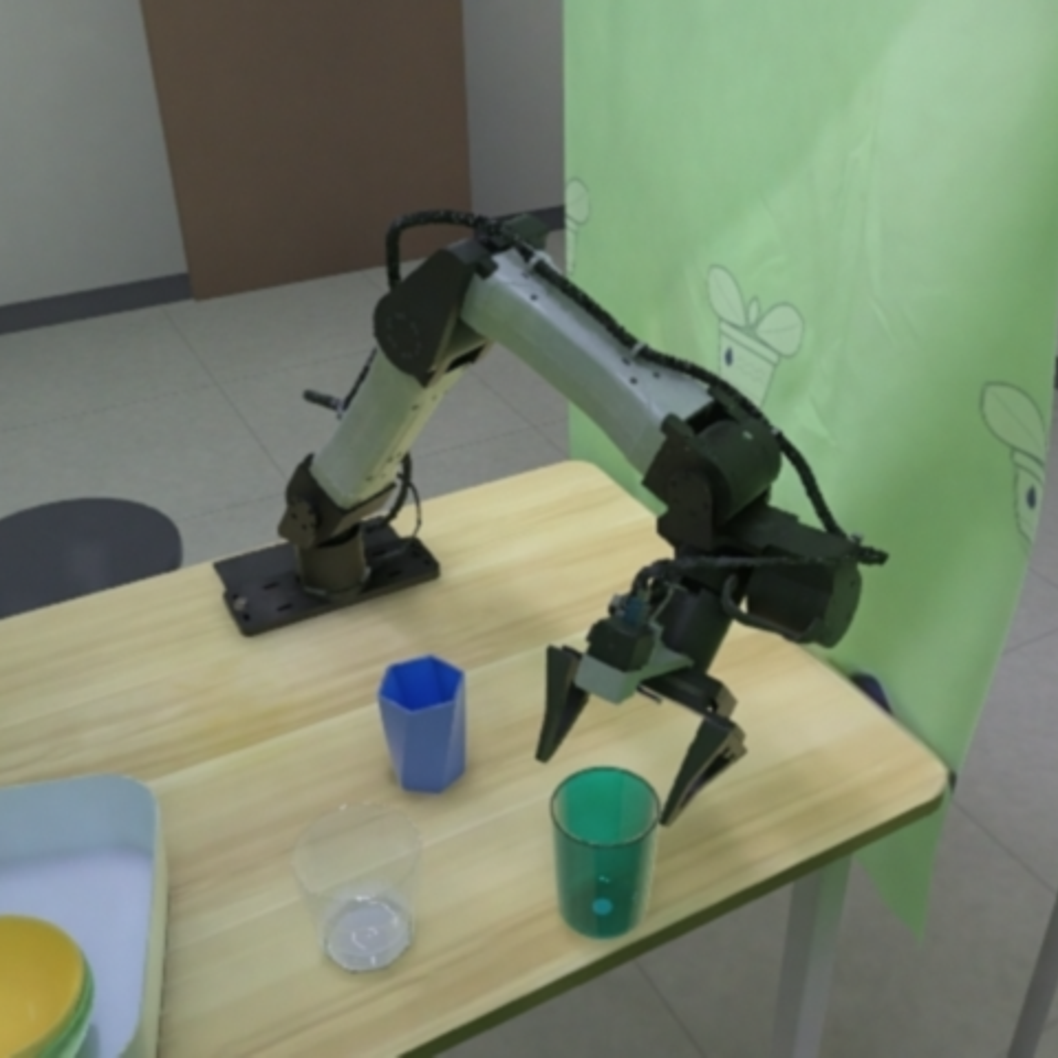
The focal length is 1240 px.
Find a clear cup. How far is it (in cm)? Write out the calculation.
Location: (369, 862)
Edges: (355, 802), (355, 973)
Size in the image = 973 - 802 = 171 px
Physical size: about 11.2 cm
Distance = focal length * physical size / size in the image = 1240 * 11.2 / 171 = 81.2 cm
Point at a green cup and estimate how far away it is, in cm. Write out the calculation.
Location: (600, 823)
Edges: (605, 767), (605, 938)
Size in the image = 938 - 767 = 171 px
Physical size: about 11.6 cm
Distance = focal length * physical size / size in the image = 1240 * 11.6 / 171 = 84.1 cm
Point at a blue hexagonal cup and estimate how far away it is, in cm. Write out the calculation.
Location: (424, 717)
Edges: (420, 656), (420, 791)
Size in the image = 791 - 656 = 135 px
Physical size: about 10.5 cm
Distance = focal length * physical size / size in the image = 1240 * 10.5 / 135 = 96.4 cm
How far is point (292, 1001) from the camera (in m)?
0.819
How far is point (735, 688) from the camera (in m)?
1.089
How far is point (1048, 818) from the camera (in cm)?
196.6
